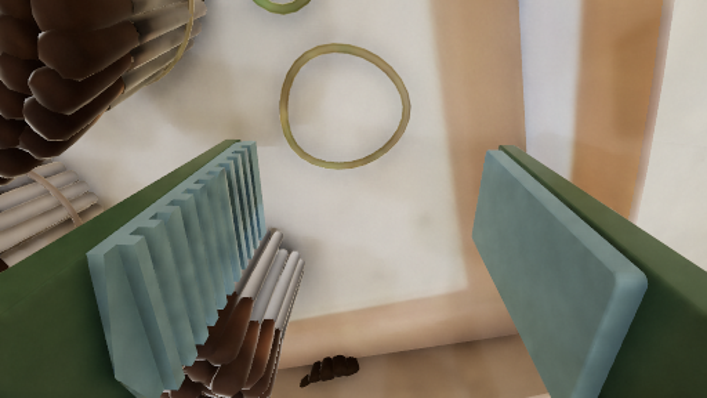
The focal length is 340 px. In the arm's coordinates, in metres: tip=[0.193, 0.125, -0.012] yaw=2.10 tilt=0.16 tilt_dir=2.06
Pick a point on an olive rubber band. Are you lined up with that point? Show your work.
Olive rubber band: at (285, 125)
Going straight down, the gripper lands at: (349, 142)
Gap right in the picture ≈ -0.022 m
Gap up in the picture ≈ 0.007 m
Picture right, in the arm's axes = (cos(yaw), sin(yaw)) = (cos(2.10), sin(2.10)) = (-0.505, 0.863)
Picture up, in the arm's axes = (-sin(yaw), cos(yaw)) = (-0.863, -0.505)
Move = gap right × picture right + gap up × picture up = -0.022 × (-0.505, 0.863) + 0.007 × (-0.863, -0.505) = (0.005, -0.023) m
Goal = tip + move = (0.193, 0.125) + (0.005, -0.023) = (0.198, 0.102) m
Length of the move = √(0.005² + (-0.023)²) = 0.024 m
Lined up (within 0.02 m)? 0.024 ≥ 0.02, so no
